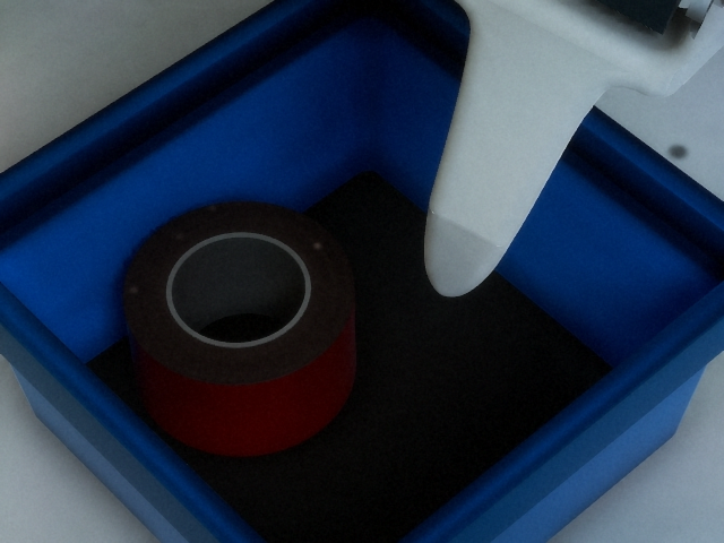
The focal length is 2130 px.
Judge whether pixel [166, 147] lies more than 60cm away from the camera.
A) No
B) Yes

A

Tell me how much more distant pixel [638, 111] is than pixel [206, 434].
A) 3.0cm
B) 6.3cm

B

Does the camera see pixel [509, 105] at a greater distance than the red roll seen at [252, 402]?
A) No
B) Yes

A

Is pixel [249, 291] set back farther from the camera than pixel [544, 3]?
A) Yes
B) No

A

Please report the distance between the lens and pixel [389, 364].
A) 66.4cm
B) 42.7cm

B

